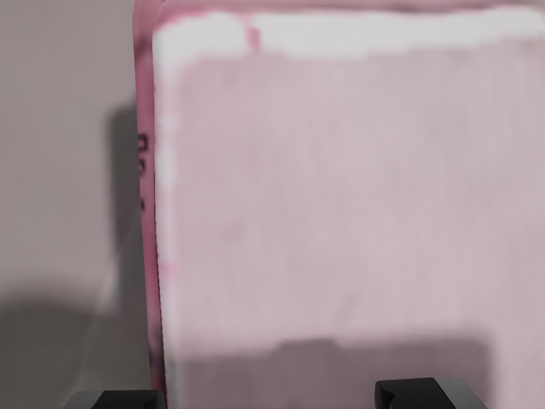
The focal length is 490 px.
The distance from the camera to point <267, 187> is 12.0 centimetres.
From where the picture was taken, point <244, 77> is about 11.6 centimetres away.
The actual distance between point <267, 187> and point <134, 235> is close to 13.7 centimetres.
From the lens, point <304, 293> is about 12.7 centimetres away.
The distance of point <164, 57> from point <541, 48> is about 10.2 centimetres.
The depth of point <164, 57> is 11.0 centimetres.
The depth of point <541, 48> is 13.5 centimetres.
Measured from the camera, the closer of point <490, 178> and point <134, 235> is point <490, 178>.
